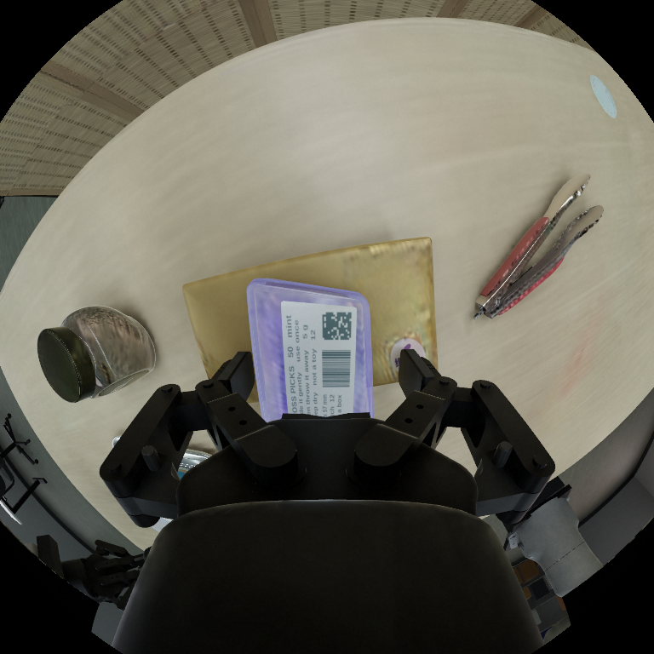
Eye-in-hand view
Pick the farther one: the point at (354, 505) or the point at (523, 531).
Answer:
the point at (523, 531)
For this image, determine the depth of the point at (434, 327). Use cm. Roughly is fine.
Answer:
about 16 cm
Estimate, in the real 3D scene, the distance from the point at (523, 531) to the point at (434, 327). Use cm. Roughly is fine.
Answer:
about 61 cm
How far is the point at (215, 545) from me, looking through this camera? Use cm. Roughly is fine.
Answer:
about 2 cm
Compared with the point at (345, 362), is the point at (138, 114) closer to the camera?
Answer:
no
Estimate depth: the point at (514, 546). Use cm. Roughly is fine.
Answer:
about 40 cm
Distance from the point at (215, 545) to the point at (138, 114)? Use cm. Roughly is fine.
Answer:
about 112 cm
